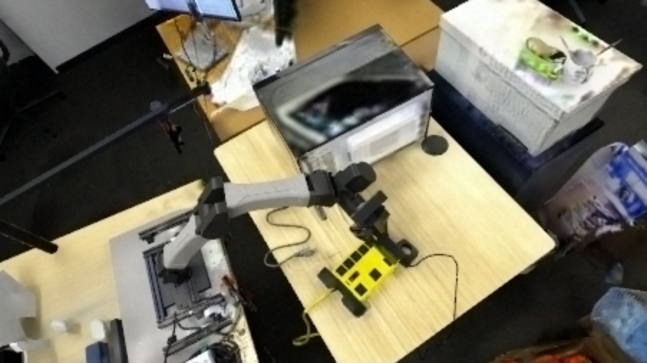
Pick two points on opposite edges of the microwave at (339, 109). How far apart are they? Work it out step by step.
Actual span ≈ 44.5 cm
Endpoints: (275, 138), (423, 72)
Span in the image = √((423 - 275)² + (138 - 72)²) = 162 px
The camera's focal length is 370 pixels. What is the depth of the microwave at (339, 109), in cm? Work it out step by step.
Depth = focal length · actual span / span in the image = 370 · 44.5 / 162 = 101.6 cm
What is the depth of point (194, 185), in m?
1.274
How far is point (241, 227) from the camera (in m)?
2.120
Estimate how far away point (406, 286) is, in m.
1.023
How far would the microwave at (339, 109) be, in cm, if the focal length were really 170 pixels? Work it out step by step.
Depth = focal length · actual span / span in the image = 170 · 44.5 / 162 = 46.7 cm
